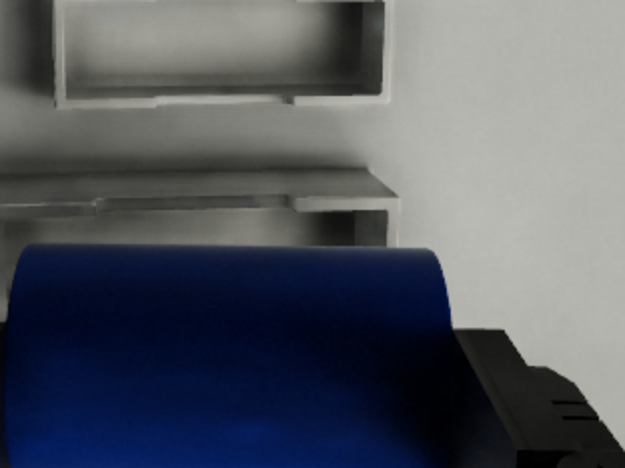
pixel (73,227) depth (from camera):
19.4 cm.
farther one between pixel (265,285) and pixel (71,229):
Pixel (71,229).
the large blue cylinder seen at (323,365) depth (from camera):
14.7 cm.
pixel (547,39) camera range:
20.3 cm.
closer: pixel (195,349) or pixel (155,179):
Pixel (195,349).
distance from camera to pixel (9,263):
19.3 cm.
